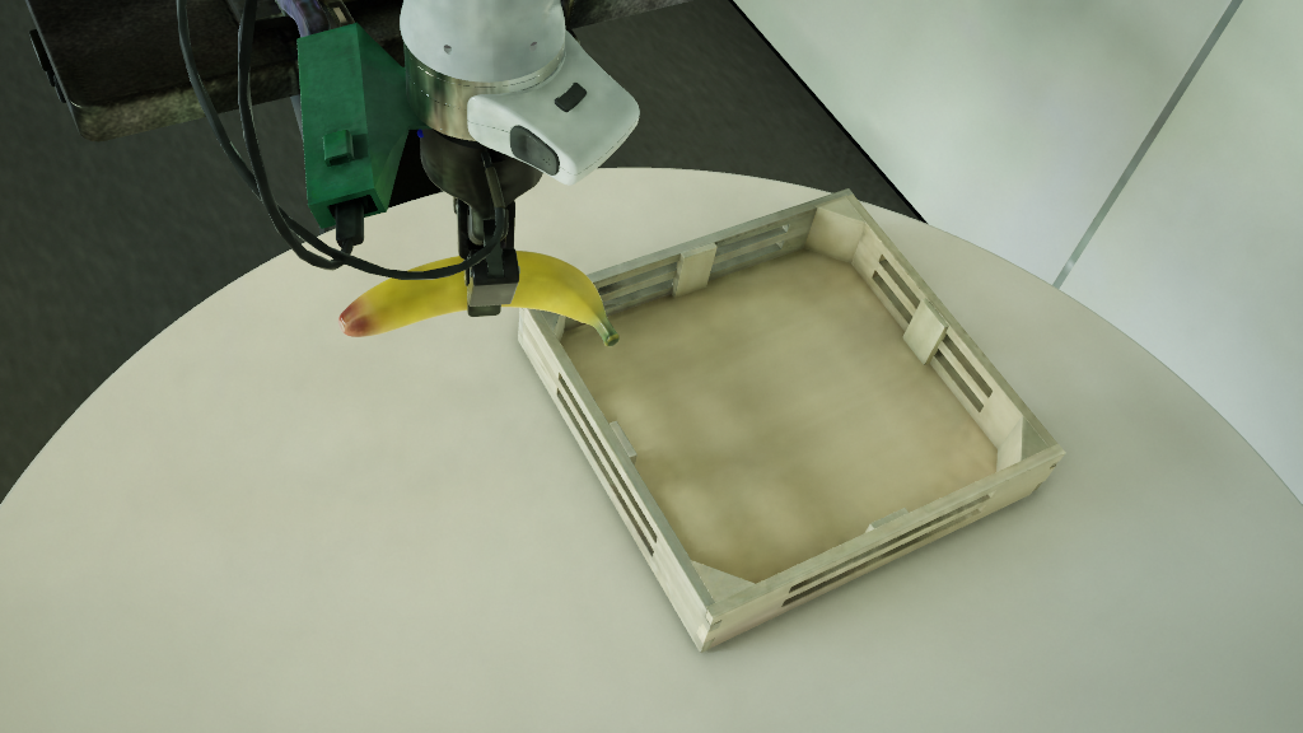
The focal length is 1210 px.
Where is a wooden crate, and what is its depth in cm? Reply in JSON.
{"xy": [781, 456], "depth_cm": 89.5}
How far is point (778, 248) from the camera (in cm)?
100.3
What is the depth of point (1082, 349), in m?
1.003
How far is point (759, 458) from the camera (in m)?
0.891
